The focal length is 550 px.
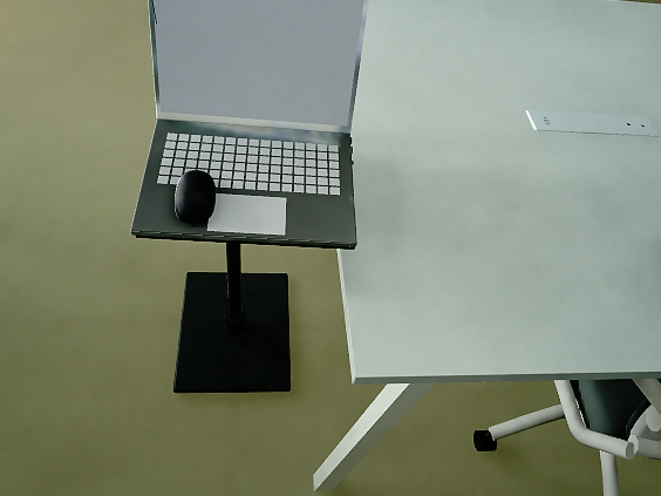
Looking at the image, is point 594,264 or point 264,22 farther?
point 594,264

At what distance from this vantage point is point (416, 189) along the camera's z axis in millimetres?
1036

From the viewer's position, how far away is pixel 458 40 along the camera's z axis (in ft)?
4.576

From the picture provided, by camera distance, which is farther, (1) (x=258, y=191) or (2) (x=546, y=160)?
(2) (x=546, y=160)

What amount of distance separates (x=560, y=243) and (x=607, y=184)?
22.1 centimetres

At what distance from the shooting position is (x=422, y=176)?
41.73 inches

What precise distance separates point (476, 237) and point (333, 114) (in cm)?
33.2

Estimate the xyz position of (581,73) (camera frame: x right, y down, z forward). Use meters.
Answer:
(0.624, -0.433, 1.367)

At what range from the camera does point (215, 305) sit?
5.439 ft

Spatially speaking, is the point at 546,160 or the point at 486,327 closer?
the point at 486,327

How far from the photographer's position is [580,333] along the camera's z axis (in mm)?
875

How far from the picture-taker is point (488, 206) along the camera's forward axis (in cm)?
102.9

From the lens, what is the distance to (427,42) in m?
1.369

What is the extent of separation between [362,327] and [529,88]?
797 millimetres

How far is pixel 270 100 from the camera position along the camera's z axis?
0.883 metres

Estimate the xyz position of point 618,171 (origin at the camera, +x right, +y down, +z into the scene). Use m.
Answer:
(0.595, -0.158, 1.141)

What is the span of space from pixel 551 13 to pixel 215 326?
131.1 centimetres
